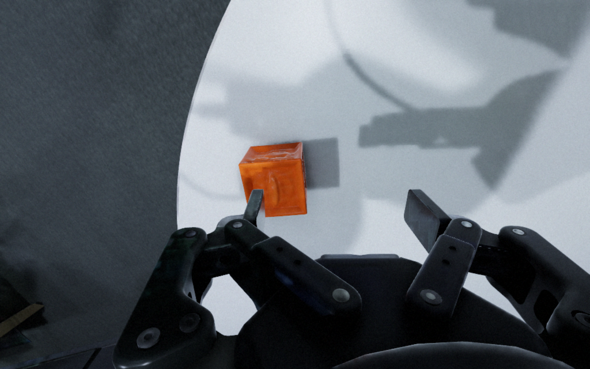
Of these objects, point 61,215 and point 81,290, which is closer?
point 61,215

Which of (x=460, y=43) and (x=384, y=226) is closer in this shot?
(x=460, y=43)

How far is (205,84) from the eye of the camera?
0.817ft

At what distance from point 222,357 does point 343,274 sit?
4.4 cm

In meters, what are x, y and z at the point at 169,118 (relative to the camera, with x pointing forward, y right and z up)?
(1.015, -0.478, 0.251)

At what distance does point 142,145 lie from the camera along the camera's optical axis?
1.066 m

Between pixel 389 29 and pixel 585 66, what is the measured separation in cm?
17.6

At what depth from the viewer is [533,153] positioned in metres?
0.267

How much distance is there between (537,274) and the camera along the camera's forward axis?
0.315ft

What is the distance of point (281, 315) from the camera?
76 millimetres

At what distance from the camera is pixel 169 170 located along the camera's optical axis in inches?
43.60

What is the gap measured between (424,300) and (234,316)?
0.362m

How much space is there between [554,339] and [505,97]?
0.243m

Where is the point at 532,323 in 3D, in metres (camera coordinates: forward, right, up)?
(0.098, 0.087, -0.051)

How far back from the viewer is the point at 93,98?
3.261 ft

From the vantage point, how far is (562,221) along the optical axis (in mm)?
299

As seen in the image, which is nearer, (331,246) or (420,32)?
(420,32)
